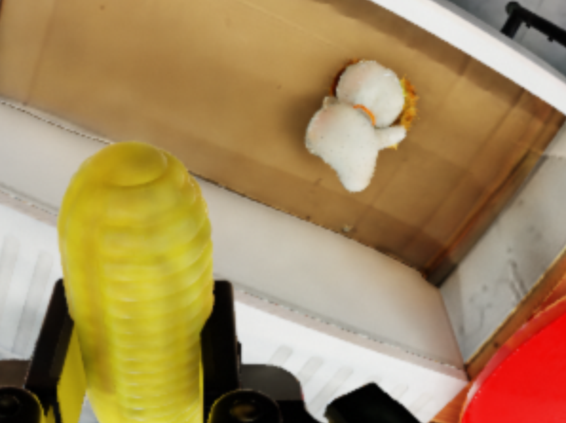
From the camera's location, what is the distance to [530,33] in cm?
76.0

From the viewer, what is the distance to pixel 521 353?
0.289 meters

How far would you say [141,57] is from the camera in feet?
0.966

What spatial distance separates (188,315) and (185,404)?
0.091 feet

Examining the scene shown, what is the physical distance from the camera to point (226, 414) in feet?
0.296

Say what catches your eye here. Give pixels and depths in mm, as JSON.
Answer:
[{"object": "yellow corn", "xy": [152, 401], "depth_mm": 114}]

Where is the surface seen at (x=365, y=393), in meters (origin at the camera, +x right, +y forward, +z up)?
(0.014, 0.091, -0.030)

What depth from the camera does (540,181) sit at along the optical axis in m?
0.315

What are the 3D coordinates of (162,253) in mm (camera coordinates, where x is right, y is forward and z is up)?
(-20, 95, -7)

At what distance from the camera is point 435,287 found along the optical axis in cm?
37.6

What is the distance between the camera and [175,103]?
31.2cm

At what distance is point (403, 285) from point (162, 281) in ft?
0.920

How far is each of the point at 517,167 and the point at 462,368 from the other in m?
0.122

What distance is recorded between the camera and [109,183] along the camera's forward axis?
93 millimetres

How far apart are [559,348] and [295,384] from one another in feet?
0.792
